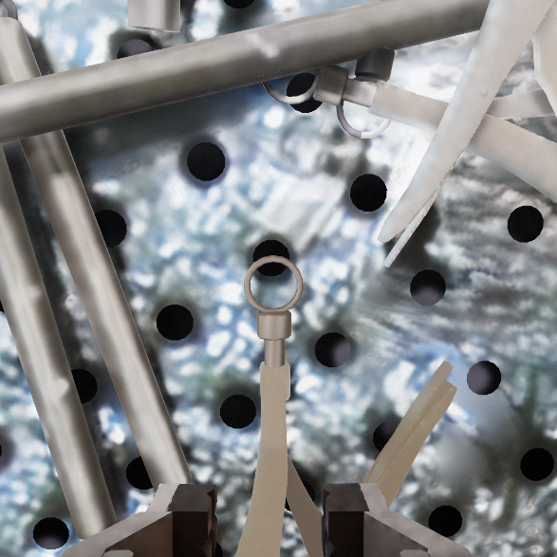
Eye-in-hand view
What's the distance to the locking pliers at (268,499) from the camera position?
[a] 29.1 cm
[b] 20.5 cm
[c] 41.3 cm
b
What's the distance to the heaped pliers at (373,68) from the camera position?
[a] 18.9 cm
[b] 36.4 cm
a
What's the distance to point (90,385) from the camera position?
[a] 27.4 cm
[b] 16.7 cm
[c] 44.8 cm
a
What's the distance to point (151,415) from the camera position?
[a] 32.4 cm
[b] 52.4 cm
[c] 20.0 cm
c
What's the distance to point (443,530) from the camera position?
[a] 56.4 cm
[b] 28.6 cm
b
